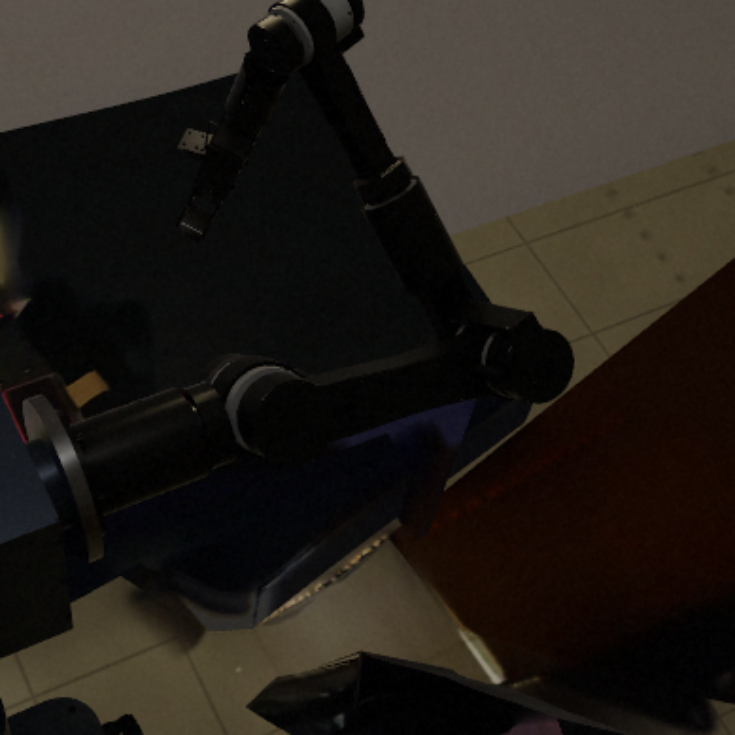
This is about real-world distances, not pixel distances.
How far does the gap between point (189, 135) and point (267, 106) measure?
0.569 feet

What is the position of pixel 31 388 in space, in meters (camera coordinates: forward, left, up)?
(1.943, 0.505, -0.031)

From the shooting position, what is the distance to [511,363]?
1268mm

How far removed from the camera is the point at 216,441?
125.2 cm

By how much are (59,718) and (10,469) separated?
114.2 centimetres

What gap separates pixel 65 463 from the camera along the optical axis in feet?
3.787

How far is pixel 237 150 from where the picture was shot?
136.0 cm

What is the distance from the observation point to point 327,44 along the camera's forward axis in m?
1.250

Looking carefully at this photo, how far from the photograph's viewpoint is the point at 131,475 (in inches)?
47.78

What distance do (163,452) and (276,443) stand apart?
107mm

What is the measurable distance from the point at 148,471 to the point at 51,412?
0.351 feet

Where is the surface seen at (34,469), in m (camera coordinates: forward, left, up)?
(1.128, 0.291, -0.089)

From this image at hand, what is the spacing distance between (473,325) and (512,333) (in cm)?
7.0

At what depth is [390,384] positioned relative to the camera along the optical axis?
49.93 inches

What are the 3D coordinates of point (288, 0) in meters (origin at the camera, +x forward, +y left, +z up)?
(1.236, 0.075, 0.341)

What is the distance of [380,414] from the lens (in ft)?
4.162

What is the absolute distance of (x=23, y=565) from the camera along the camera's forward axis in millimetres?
1132

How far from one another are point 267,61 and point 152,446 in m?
0.382
